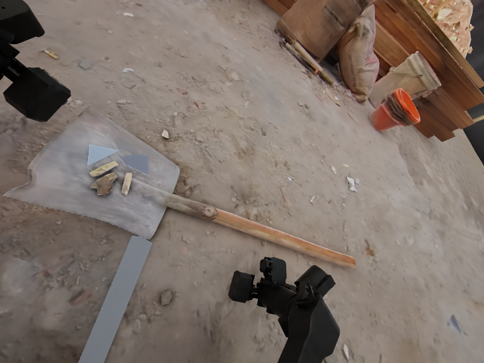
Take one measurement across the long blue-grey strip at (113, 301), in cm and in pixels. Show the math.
Physical size ≈ 4.6 cm
Edges: (105, 298), (126, 306)
Apparent size = sqrt((126 - 105)^2 + (306 - 298)^2) = 22 px
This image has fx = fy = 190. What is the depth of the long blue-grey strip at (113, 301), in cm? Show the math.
Depth = focal length * physical size / apparent size = 190 * 4.6 / 22 = 39.7 cm
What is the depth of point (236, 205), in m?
0.629
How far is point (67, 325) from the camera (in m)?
0.359
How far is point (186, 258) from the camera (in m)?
0.498
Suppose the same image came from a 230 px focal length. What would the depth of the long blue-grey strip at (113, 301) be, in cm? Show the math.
Depth = focal length * physical size / apparent size = 230 * 4.6 / 22 = 48.1 cm
